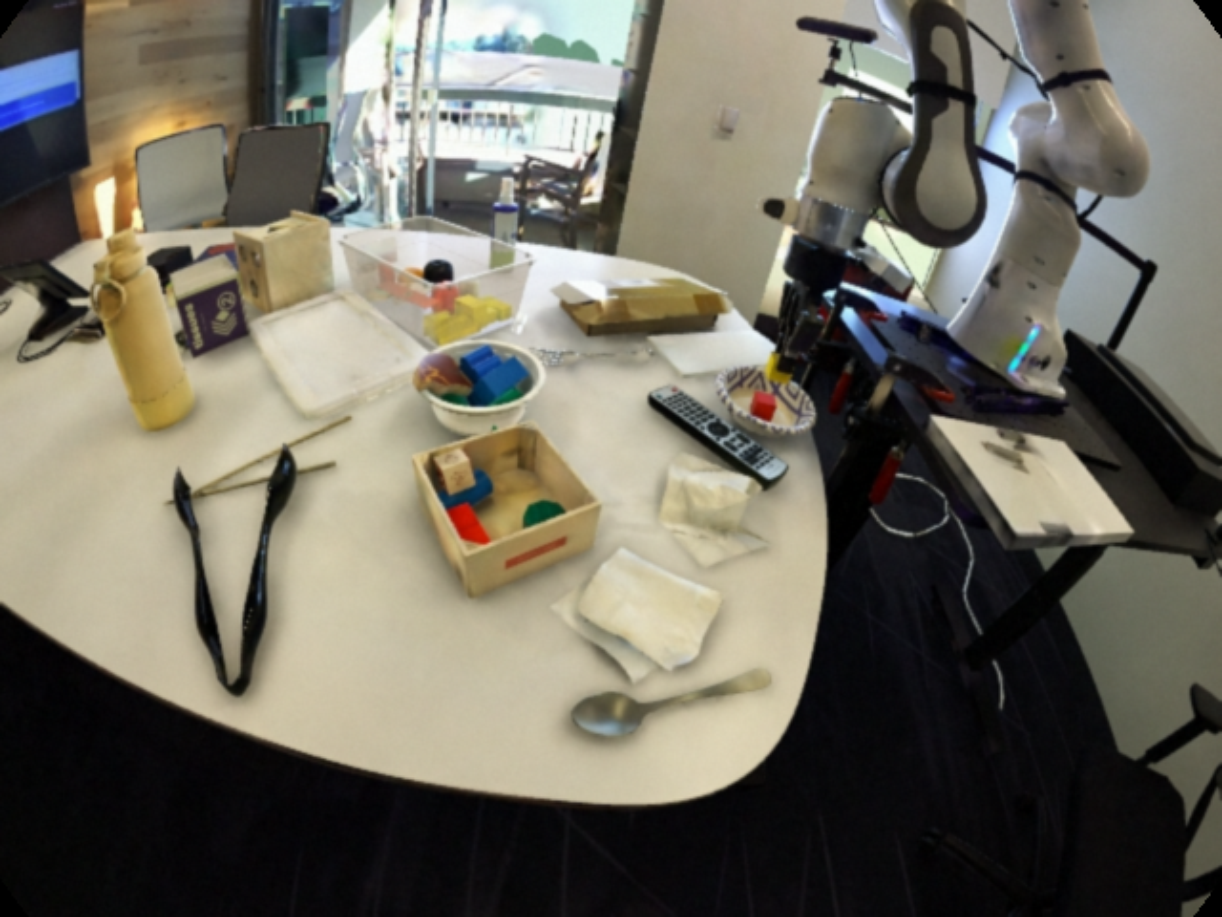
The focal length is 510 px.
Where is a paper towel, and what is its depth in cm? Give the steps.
Pixel: (655, 616)
Endpoints: (599, 568), (697, 655)
Apparent size = sqrt((697 - 599)^2 + (655 - 568)^2) = 131 px
Physical size ≈ 11.3 cm
Depth = focal length * physical size / apparent size = 510 * 11.3 / 131 = 44.0 cm
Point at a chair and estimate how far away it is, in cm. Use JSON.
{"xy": [1083, 791], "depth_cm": 49.9}
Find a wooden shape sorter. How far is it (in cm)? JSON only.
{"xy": [300, 247], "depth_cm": 71.4}
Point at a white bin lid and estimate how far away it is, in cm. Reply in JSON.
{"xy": [338, 346], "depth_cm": 67.2}
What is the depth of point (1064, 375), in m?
0.843
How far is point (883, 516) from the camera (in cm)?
172.9
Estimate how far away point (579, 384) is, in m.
0.695
